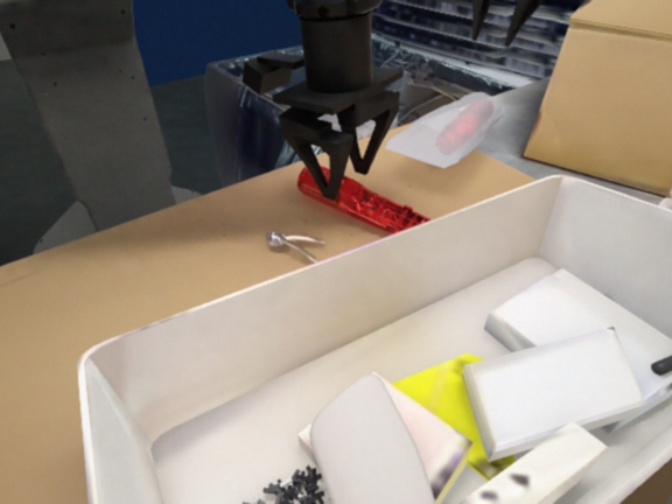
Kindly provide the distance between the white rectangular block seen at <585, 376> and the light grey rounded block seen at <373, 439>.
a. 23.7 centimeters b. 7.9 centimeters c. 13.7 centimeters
c
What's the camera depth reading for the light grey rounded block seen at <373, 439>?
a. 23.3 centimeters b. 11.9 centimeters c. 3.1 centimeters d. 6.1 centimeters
a
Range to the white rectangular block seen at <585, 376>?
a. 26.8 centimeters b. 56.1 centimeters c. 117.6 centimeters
a
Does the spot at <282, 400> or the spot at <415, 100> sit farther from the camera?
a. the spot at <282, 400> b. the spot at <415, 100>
b
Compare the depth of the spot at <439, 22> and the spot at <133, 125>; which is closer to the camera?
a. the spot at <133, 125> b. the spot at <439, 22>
a
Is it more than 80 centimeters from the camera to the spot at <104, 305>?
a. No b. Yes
a
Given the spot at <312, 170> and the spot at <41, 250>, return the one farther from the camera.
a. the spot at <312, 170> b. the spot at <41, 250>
b
